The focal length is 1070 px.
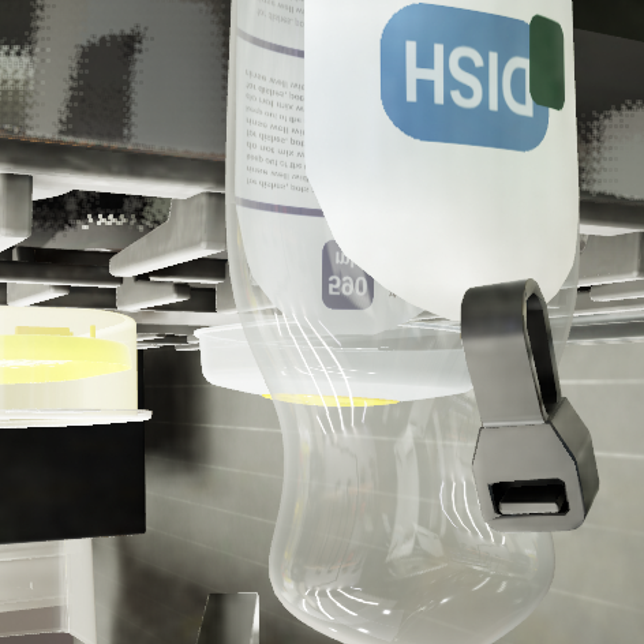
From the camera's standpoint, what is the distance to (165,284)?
495 millimetres

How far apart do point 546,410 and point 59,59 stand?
0.797 ft

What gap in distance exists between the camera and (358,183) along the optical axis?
20.3 centimetres

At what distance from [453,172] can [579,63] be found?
0.19 m

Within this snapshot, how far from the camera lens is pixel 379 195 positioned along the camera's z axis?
0.20m

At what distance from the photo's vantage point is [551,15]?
0.23 metres

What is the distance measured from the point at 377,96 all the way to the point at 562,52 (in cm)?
4.8

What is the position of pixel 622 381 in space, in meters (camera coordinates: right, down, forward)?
(0.191, 0.038, 0.689)

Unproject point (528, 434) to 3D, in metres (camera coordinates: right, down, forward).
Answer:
(0.013, 0.007, 0.070)

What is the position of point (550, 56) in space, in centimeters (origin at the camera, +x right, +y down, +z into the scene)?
(4.6, -5.4, 22.6)

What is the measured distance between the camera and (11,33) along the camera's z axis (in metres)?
0.28

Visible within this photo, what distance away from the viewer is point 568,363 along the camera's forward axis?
0.73 meters

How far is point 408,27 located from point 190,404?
1.13 meters

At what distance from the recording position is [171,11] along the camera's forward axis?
0.30 metres

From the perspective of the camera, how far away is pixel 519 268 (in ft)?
0.70

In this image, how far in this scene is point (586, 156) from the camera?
376 mm

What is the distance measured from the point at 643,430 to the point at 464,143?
19.79 inches
